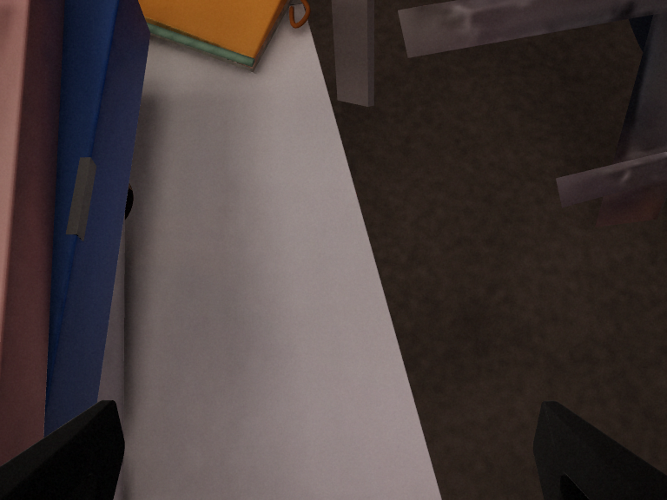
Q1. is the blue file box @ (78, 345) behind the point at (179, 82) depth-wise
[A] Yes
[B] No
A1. B

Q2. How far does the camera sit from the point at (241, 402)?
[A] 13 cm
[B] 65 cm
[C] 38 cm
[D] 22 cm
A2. C

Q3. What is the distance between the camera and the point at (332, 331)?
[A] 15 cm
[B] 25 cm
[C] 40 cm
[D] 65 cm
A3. C

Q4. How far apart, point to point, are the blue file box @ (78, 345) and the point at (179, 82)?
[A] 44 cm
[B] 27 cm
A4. B

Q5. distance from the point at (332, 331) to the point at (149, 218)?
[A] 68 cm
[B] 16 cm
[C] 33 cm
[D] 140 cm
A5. B

